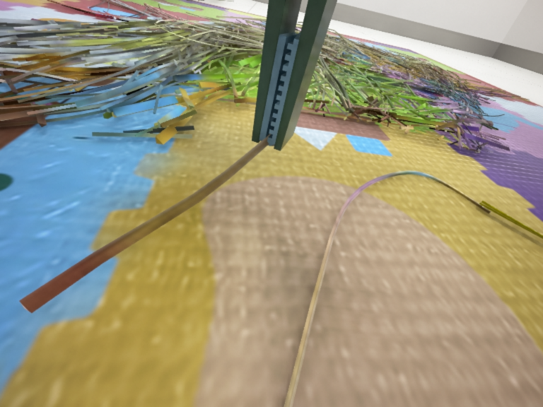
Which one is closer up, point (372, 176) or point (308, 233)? Point (308, 233)
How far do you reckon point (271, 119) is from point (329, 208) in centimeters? Approximately 7.2 centimetres
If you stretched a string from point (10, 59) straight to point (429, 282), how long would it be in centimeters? Approximately 35.6 centimetres
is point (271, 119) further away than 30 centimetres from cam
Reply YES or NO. NO
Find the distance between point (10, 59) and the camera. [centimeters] Approximately 23.8 centimetres
